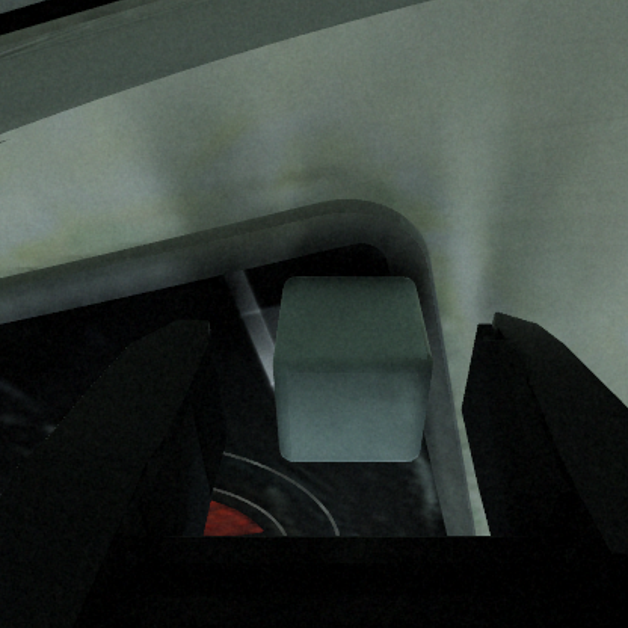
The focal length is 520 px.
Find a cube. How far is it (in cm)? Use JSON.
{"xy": [373, 382], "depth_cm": 8.0}
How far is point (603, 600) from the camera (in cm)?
5.6
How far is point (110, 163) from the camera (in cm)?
9.0
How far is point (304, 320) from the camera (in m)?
0.085
